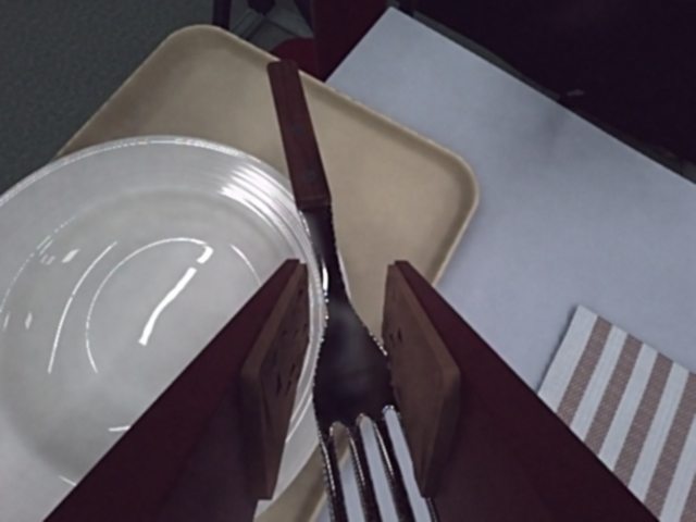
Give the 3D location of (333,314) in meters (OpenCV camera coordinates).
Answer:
(-0.004, 0.015, 0.070)

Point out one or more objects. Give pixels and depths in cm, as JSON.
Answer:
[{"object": "fork", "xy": [344, 399], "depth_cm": 6.3}]

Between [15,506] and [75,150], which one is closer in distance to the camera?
[15,506]

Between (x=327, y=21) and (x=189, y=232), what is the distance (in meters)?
0.444

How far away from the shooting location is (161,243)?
0.531 ft

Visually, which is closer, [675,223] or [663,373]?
[663,373]

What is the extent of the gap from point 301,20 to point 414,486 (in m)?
1.435

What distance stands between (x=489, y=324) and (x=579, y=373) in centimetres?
6.4

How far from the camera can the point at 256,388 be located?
2.8cm

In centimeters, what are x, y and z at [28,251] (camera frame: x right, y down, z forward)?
(-17.5, -0.5, 13.6)

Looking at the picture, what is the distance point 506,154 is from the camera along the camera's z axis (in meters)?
0.201

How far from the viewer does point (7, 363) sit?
0.422 feet

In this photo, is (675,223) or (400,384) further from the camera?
(675,223)

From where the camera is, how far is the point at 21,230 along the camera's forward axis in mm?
136

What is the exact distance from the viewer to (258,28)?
101.4cm

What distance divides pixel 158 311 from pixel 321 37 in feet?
1.682

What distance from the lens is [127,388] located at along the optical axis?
0.472 ft

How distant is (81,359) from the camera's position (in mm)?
146
